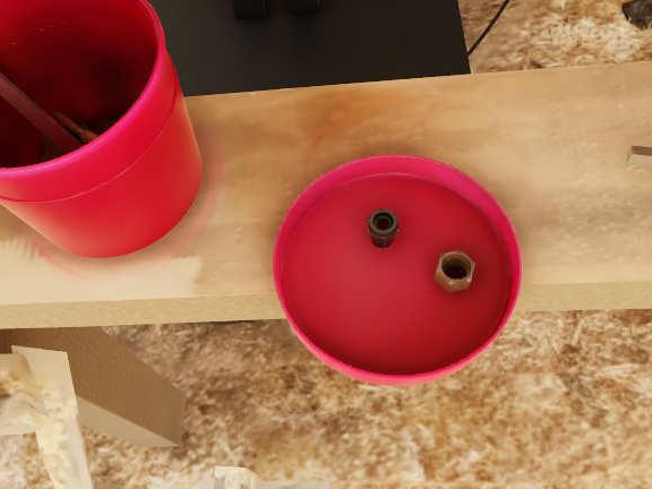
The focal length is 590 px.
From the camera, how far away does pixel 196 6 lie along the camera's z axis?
102.6cm

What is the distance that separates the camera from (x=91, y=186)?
249 millimetres

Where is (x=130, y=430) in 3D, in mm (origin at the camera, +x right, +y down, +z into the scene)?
(-262, 250, 773)

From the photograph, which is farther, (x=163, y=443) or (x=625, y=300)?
(x=163, y=443)

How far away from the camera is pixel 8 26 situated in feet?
0.94

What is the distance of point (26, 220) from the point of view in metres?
0.28

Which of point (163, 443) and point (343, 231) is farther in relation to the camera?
point (163, 443)

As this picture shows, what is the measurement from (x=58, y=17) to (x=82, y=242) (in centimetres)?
11.7

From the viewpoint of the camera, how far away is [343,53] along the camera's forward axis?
0.95 metres

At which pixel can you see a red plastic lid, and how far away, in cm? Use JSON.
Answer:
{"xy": [363, 316], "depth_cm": 29.0}

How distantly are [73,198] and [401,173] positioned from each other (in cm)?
17.0

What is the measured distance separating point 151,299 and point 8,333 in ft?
0.78

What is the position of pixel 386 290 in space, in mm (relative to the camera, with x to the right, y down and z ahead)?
(30, 23, 296)

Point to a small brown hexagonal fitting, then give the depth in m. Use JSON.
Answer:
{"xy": [460, 260], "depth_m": 0.293}

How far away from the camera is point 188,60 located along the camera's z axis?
971 mm

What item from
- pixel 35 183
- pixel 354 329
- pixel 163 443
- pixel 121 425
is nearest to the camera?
pixel 35 183

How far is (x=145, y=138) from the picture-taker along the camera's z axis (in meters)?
0.25

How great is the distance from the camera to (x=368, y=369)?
10.97 inches

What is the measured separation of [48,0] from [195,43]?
0.74m
